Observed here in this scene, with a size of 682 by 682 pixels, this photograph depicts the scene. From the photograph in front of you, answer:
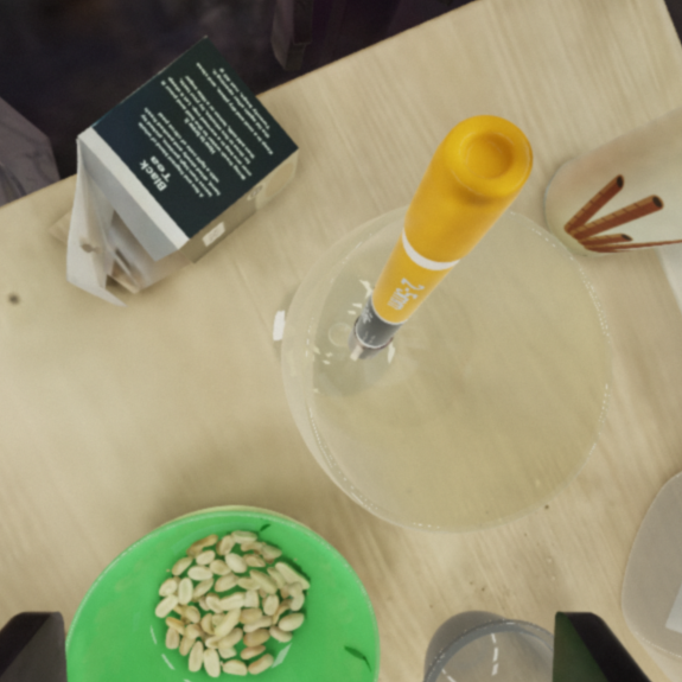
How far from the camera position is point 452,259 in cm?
10.8

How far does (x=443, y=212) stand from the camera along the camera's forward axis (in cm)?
9.0

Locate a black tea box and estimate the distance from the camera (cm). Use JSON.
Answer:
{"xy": [174, 192], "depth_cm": 24.7}

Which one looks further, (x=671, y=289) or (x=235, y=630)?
(x=671, y=289)

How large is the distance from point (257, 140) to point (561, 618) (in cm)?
23.1

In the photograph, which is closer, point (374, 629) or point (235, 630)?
point (374, 629)

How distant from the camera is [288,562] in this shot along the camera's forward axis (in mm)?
323

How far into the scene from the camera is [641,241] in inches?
11.37

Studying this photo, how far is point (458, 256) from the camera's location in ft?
0.351

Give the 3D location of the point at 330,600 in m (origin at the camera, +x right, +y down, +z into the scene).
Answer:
(-0.007, 0.156, 0.314)

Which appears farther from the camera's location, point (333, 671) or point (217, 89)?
point (333, 671)

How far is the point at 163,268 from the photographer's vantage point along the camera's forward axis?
0.303 meters

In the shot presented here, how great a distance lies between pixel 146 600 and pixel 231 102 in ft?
0.926

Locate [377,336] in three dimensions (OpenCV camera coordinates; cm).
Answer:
(1.3, -0.2, 18.5)

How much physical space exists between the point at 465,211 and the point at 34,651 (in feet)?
0.320

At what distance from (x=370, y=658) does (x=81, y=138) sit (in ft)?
0.980

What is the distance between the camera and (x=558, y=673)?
0.090 metres

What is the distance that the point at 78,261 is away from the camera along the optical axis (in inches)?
10.05
